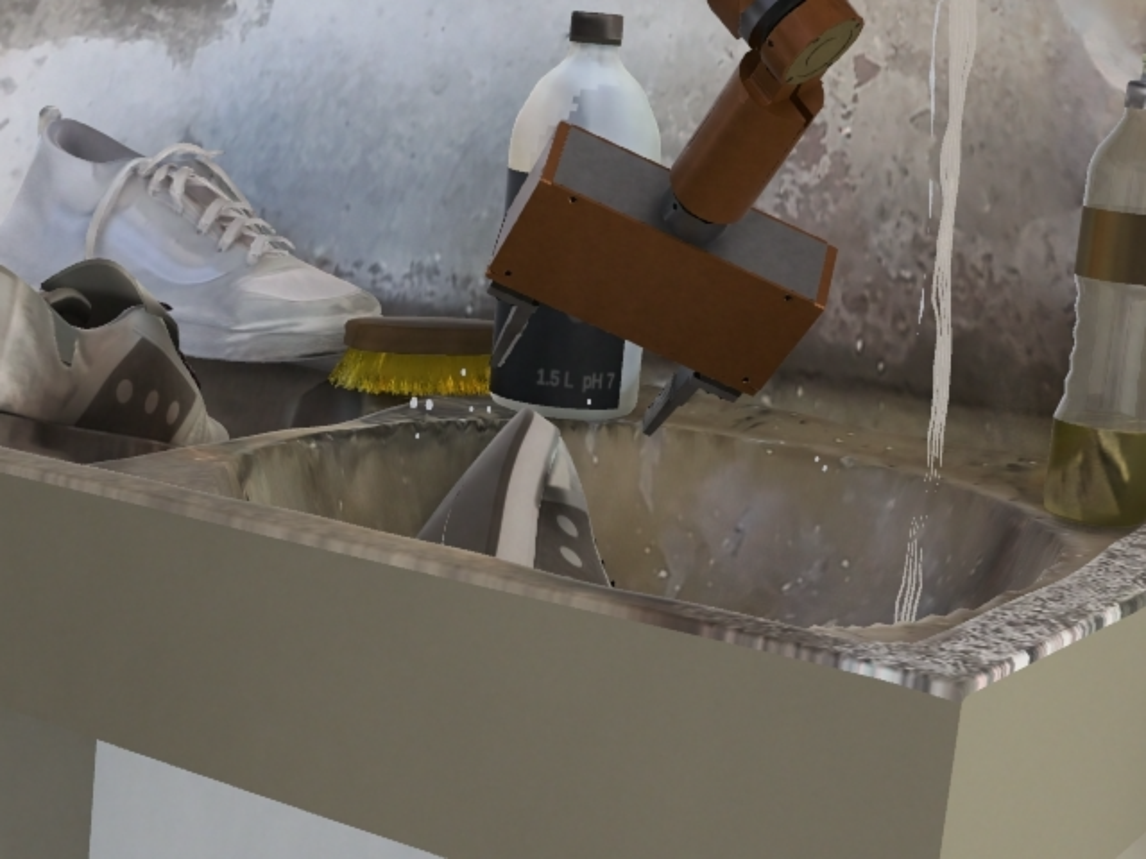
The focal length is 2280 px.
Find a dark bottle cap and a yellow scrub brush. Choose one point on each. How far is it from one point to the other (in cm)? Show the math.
Dark bottle cap: pixel (607, 27), depth ≈ 137.5 cm
Yellow scrub brush: pixel (412, 362), depth ≈ 143.1 cm
Difference in the image plane ≈ 23.4 cm
Depth difference = 143.1 - 137.5 = 5.6 cm
Distance = √(difference in the image plane² + depth difference²) = √(23.4² + 5.6²) = 24.1 cm
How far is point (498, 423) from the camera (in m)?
1.380
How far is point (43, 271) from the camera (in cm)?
154.0
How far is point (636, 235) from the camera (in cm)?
111.7
